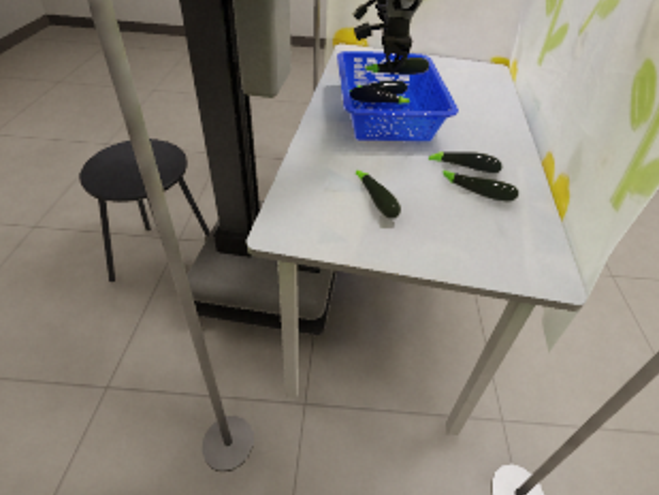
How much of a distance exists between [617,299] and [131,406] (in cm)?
175.9

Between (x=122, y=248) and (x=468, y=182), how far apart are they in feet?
4.630

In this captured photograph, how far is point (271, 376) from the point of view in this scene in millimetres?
1427

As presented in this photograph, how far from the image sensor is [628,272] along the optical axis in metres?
1.764

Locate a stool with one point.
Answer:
(120,180)

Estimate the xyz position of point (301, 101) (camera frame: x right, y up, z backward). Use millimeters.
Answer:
(-173, 949, -2614)

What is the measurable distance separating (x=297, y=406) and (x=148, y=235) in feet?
3.106

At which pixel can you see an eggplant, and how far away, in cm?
(485, 161), 96.2 cm

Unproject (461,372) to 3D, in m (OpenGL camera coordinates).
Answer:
(0.440, -0.394, -1.454)

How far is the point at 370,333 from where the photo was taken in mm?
1537

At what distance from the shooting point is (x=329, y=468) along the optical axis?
126.3 centimetres

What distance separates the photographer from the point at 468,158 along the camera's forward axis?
97.2cm

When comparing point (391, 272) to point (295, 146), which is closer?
point (391, 272)

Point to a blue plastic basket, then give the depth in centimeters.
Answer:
(425,94), 114.6 centimeters

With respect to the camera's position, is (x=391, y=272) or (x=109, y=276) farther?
(x=109, y=276)

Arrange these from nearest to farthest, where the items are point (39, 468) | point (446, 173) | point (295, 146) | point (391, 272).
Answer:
point (391, 272) → point (446, 173) → point (295, 146) → point (39, 468)

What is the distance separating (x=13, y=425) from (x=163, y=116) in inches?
66.16

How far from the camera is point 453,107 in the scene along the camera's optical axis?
0.982 metres

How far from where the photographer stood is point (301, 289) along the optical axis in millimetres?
1411

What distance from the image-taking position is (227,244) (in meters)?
1.457
